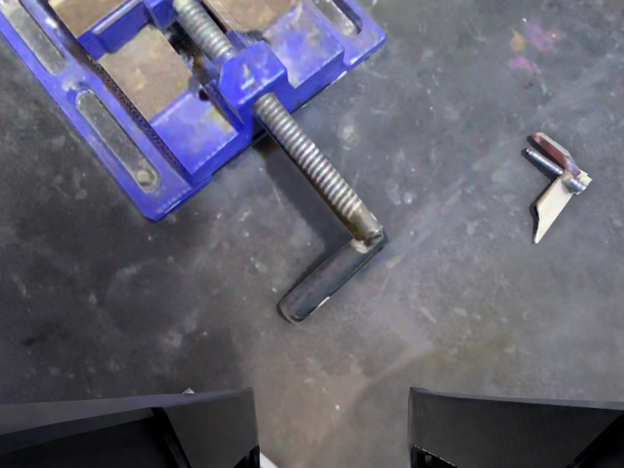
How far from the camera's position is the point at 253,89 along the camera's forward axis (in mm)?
209

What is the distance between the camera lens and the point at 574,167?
24.6 centimetres

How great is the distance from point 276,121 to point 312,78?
40mm

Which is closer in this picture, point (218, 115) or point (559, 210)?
point (218, 115)

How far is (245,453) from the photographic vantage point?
67mm

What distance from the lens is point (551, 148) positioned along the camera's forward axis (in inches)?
9.86

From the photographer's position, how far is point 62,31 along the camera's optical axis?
25.6cm

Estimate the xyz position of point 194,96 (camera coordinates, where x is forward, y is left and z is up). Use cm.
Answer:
(23.1, 5.8, 6.7)

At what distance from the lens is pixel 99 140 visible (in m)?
0.249

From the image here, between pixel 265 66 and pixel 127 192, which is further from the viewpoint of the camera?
pixel 127 192

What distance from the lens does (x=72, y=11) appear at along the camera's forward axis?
21.1cm

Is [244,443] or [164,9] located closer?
[244,443]

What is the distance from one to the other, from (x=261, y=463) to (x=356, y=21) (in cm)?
23.5

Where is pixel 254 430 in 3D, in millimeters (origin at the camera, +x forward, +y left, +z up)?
(76, 9, -32)

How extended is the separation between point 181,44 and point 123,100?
0.146 ft

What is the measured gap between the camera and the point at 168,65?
23.2 cm

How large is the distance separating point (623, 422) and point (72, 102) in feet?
0.912

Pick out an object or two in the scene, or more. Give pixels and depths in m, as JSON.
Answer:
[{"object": "cream angled plate", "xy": [547, 208], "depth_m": 0.250}]
